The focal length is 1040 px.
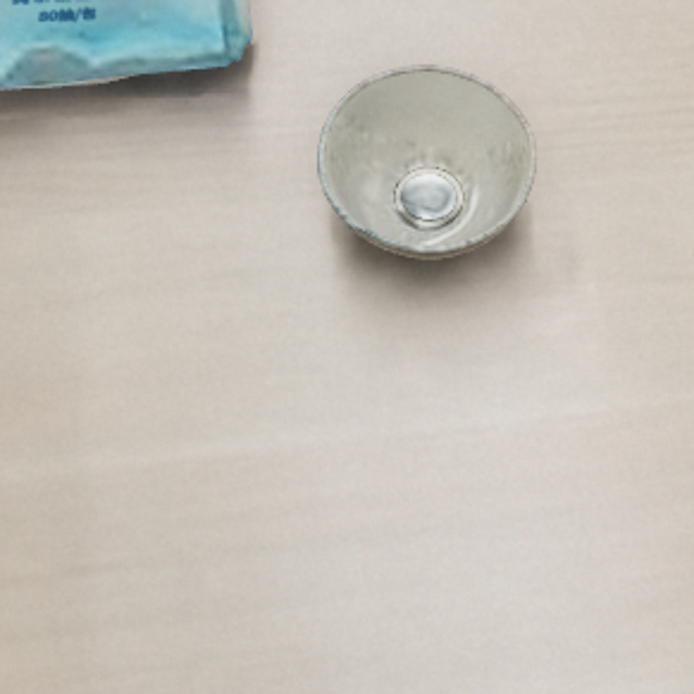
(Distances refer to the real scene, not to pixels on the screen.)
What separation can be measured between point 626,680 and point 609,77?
0.23 metres

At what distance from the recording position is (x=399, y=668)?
1.034ft

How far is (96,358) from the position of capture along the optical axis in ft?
1.21

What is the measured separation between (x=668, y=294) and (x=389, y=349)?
0.332ft

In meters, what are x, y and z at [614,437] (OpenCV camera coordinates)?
(0.090, 0.030, 0.339)

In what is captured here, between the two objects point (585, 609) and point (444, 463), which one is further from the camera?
point (444, 463)

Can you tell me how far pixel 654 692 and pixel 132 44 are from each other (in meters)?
0.28

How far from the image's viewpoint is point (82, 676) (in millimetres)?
324

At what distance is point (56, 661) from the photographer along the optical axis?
32.7 cm

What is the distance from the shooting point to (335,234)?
0.38 meters

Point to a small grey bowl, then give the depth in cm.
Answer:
(432, 189), 37.4 cm

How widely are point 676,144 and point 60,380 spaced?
9.31 inches

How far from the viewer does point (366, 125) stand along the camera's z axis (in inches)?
14.58

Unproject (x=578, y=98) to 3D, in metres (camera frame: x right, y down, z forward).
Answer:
(0.089, -0.095, 0.395)

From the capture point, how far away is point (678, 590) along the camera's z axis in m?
0.32

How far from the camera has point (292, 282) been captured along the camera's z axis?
14.70 inches
